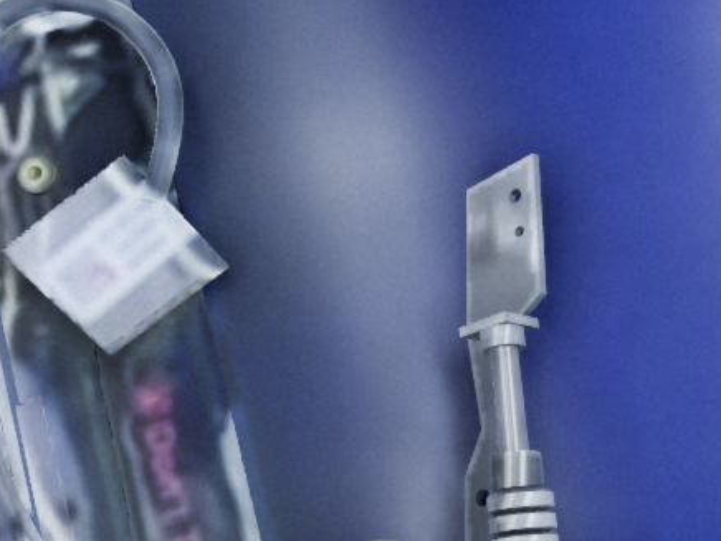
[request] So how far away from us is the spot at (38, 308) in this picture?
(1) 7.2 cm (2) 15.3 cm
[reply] 2
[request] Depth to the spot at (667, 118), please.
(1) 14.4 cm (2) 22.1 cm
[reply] 1
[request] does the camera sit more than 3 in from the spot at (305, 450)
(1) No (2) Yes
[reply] 2
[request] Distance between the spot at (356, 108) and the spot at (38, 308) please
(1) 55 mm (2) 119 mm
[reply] 1
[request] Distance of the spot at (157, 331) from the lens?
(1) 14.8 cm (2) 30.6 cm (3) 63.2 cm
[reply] 1
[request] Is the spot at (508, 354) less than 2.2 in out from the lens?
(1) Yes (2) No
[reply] 2
